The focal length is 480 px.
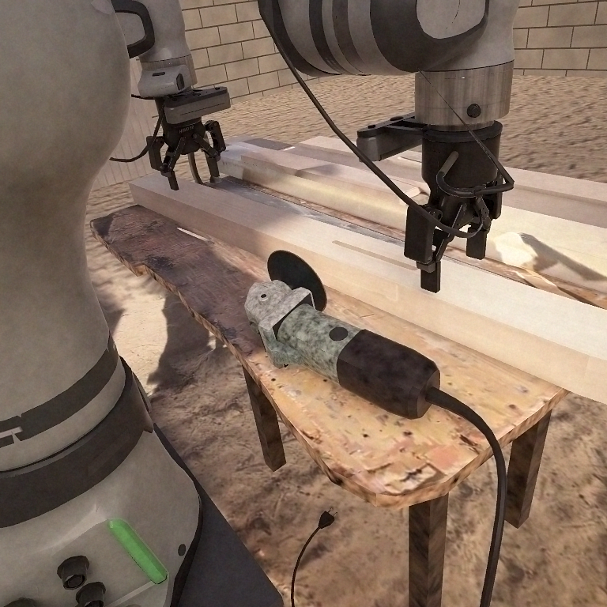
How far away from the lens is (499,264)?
68.9 cm

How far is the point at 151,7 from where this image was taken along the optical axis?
2.453ft

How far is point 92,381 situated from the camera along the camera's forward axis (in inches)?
10.88

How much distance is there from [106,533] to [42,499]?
0.151 feet

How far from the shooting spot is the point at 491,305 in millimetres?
521

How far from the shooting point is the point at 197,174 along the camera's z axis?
124.3 centimetres

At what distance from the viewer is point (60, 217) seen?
20.8cm

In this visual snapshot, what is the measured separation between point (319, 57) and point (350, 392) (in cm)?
32.2

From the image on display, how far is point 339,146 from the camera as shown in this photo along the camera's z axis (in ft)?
3.832

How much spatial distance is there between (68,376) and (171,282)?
1.679 ft

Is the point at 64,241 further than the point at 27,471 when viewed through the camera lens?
No

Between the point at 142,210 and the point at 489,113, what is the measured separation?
827 mm

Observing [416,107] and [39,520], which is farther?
[416,107]

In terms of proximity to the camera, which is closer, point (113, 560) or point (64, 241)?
point (64, 241)

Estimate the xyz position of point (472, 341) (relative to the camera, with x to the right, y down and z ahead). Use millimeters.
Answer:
(188, 42, 535)

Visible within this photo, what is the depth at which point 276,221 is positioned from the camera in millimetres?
794

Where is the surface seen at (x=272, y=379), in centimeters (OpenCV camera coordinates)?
(-3.5, 8.5, 53.5)
